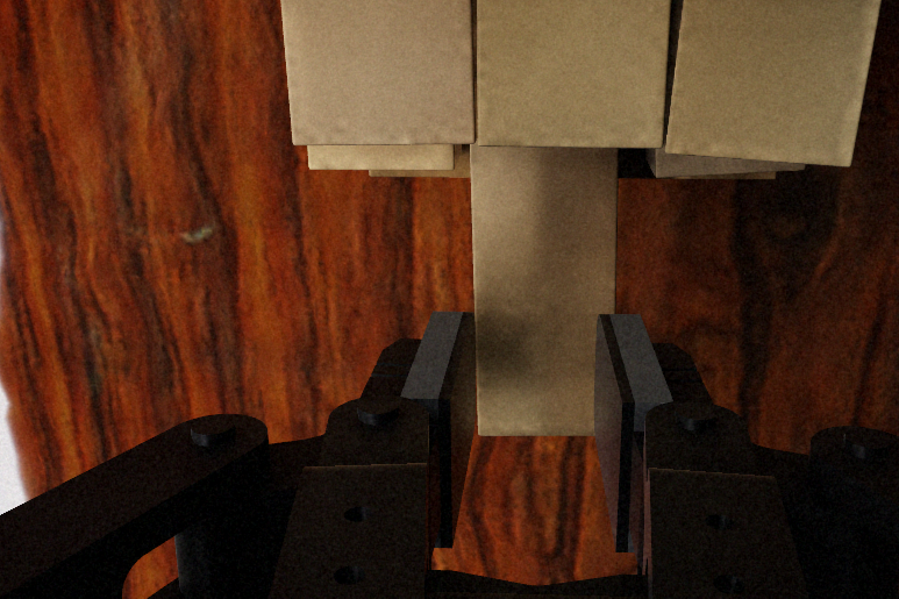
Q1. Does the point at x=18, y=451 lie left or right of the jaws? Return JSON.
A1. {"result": "left"}

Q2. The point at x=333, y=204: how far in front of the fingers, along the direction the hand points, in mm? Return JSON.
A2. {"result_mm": 89}

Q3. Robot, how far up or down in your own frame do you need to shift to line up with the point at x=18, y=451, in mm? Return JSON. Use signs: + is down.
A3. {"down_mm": 63}

